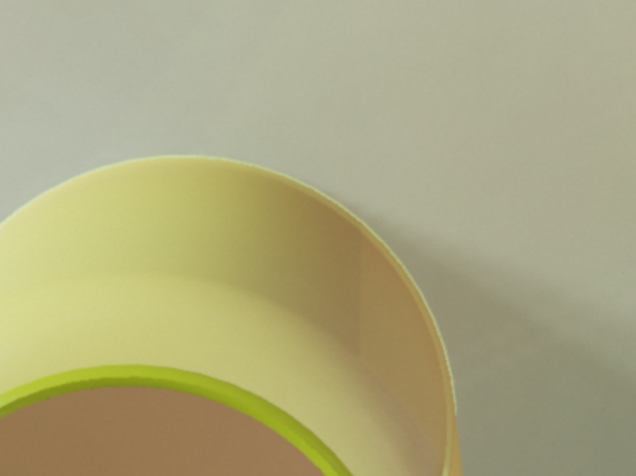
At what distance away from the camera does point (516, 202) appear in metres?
0.187

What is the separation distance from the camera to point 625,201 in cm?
18.8

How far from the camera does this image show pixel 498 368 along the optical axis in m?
0.188

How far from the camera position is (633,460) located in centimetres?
19.0

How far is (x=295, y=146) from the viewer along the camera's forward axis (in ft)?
0.607

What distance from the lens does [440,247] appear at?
187 millimetres

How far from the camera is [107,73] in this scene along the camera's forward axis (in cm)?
18.3

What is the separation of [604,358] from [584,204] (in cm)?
2.2

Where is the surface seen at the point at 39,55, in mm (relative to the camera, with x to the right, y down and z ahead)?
(-39, -26, 183)

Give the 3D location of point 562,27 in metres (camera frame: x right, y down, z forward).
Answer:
(0.035, -0.030, 0.186)

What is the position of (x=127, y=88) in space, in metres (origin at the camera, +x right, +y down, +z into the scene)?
(-0.027, -0.021, 0.183)

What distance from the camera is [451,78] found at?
18.6 centimetres

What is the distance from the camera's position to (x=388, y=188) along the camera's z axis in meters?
0.186
